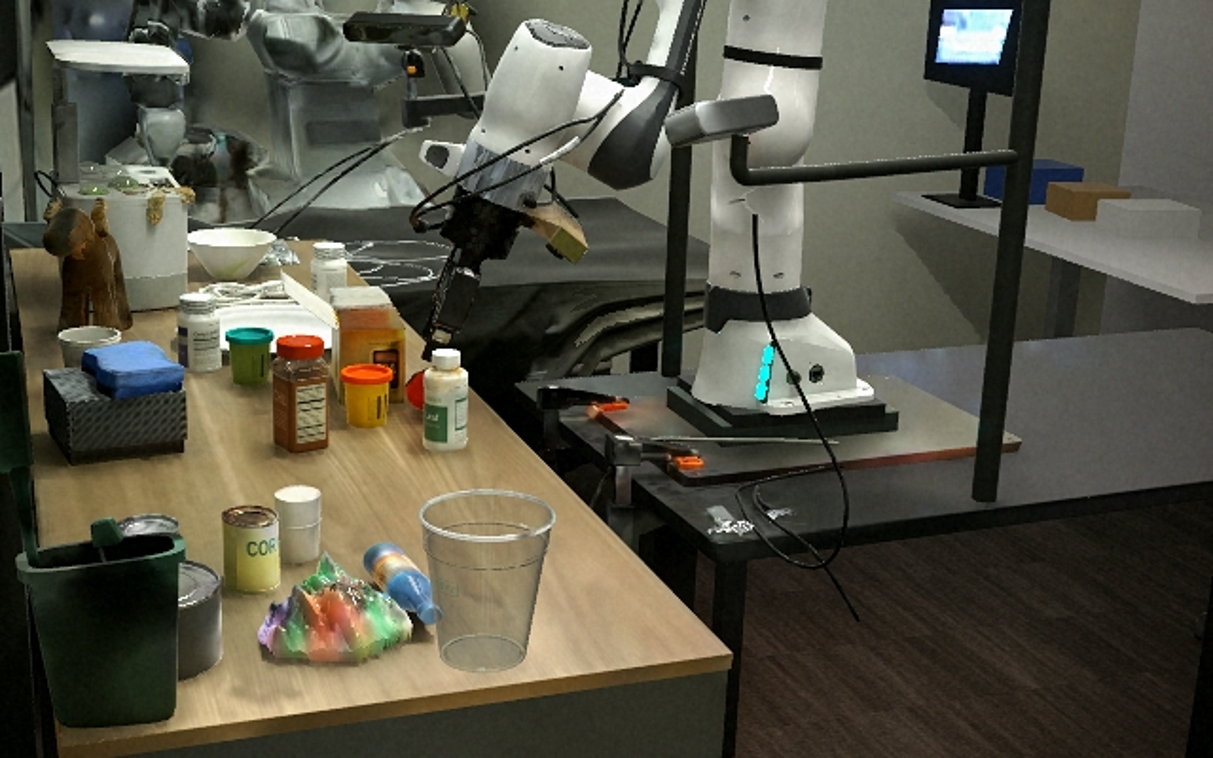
what length is the dark green container at x=99, y=650
Report lengths in metres. 0.13 m
Width across the dark green container at x=99, y=650, please. Report lengths in metres. 0.08 m
Quick one: is the clear plastic cup at x=484, y=626 under 0.03 m wide? nope
How long is the clear plastic cup at x=484, y=626, measured along its longest visible side? Report lengths in metres. 0.13 m
Can you see whether the clear plastic cup at x=484, y=626 or the brown toy moose is farther from the camera? the brown toy moose
